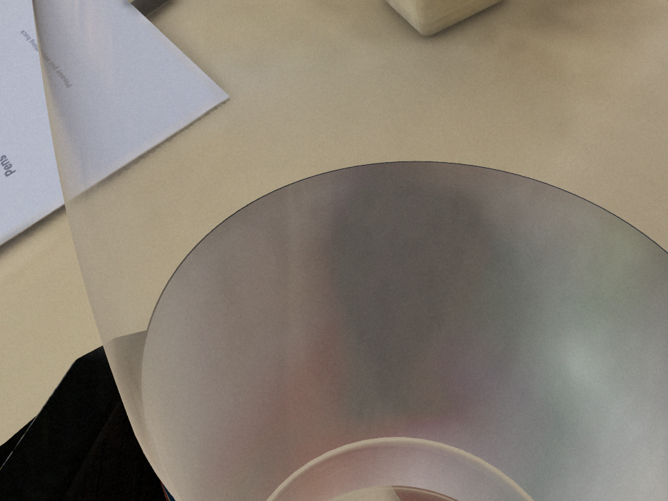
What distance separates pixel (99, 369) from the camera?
Roughly 7.6 centimetres.
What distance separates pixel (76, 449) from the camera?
Roughly 6.5 centimetres.
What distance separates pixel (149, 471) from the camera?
Roughly 8.1 centimetres.
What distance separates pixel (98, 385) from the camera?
Roughly 7.4 centimetres.
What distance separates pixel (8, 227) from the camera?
Roughly 33.7 centimetres.
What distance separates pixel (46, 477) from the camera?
Roughly 6.2 centimetres.
